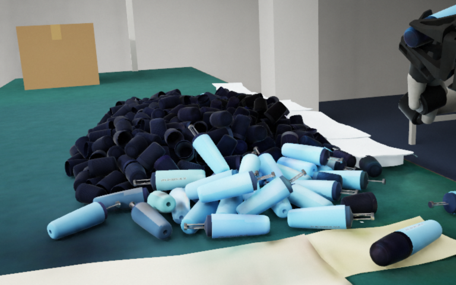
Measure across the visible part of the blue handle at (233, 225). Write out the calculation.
Physical size: about 12.7 cm
Endpoints: (184, 225), (270, 225)
Apparent size = 270 - 184 = 86 px
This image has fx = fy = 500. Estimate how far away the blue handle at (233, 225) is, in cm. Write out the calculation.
Distance from the camera = focal length * physical size / apparent size = 500 * 12.7 / 86 = 73.8 cm
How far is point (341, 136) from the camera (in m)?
1.23
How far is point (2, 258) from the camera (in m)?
0.72
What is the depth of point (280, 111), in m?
1.18
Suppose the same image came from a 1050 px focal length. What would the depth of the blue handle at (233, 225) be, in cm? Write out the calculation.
Distance from the camera = focal length * physical size / apparent size = 1050 * 12.7 / 86 = 155.1 cm
